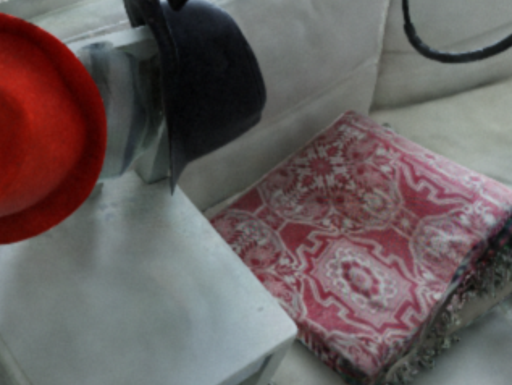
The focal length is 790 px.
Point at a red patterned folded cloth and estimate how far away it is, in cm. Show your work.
Position in the image: (409, 220)
Edges: (305, 145), (458, 323)
Size in pixels = sqrt((458 - 305)^2 + (323 - 145)^2) = 235 px
Physical size: about 36.5 cm
Distance from the camera = focal length * physical size / size in pixels = 790 * 36.5 / 235 = 122.7 cm
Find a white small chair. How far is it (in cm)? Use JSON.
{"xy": [94, 371], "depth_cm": 78.4}
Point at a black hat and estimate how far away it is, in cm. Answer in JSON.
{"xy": [209, 104], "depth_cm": 84.0}
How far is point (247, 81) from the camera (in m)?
0.85
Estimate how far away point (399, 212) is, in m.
1.19
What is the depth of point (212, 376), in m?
0.82
